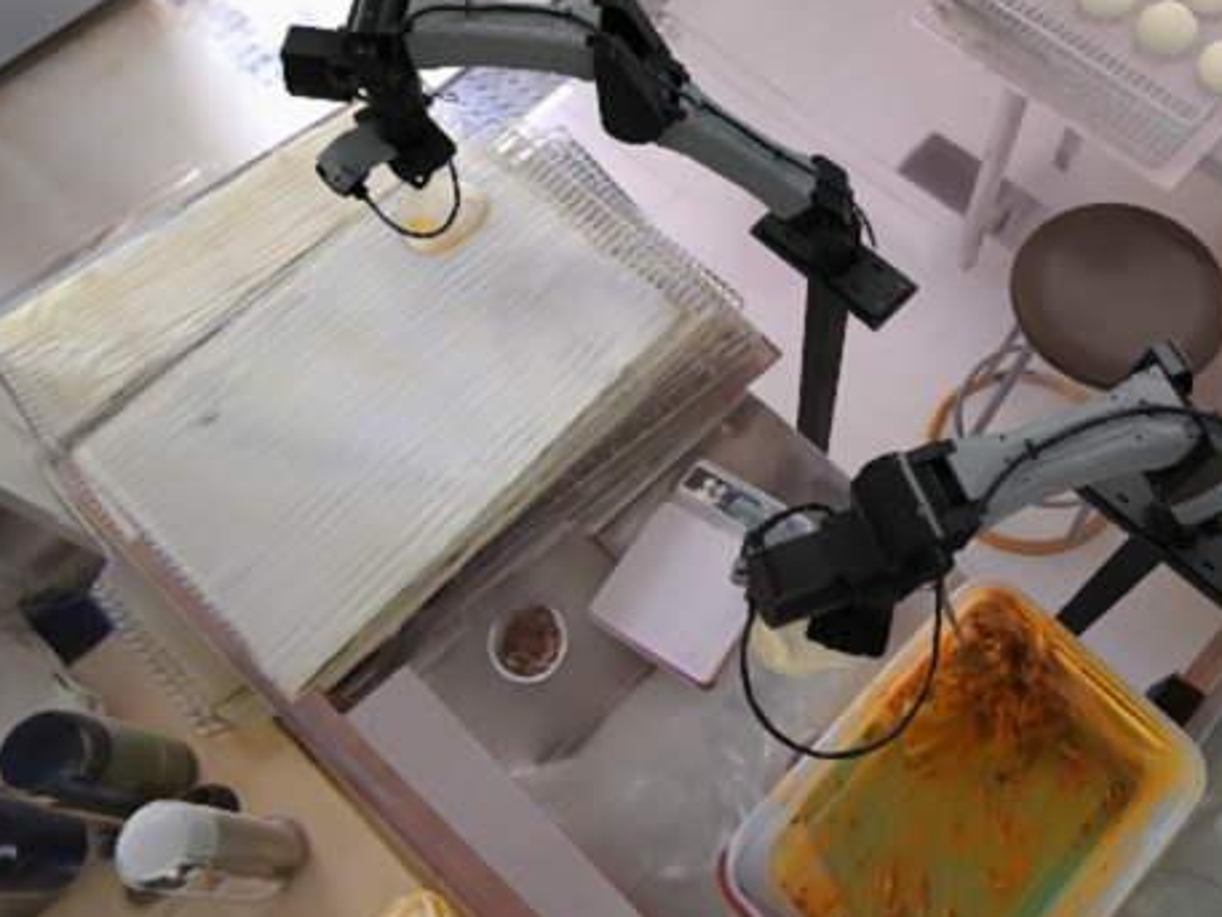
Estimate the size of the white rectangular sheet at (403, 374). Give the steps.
True size ≈ 55.9 cm
Edges: (179, 579), (570, 224)
Apparent size = √((570 − 179)² + (579 − 224)²) = 528 px
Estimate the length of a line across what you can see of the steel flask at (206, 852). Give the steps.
True size ≈ 6.9 cm
Edges: (201, 895), (212, 807)
Apparent size = √((212 − 201)² + (895 − 807)²) = 89 px
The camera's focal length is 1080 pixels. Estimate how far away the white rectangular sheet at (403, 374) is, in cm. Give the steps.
Distance from the camera = focal length × true size / apparent size = 1080 × 55.9 / 528 = 114.3 cm
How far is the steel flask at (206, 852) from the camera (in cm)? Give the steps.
Distance from the camera = focal length × true size / apparent size = 1080 × 6.9 / 89 = 83.7 cm
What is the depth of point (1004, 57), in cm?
148.9
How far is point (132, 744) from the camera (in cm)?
96.6
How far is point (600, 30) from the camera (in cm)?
99.9
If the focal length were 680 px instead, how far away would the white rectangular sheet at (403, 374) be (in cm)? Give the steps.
Distance from the camera = focal length × true size / apparent size = 680 × 55.9 / 528 = 72.0 cm
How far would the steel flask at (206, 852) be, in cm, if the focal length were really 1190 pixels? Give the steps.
Distance from the camera = focal length × true size / apparent size = 1190 × 6.9 / 89 = 92.3 cm
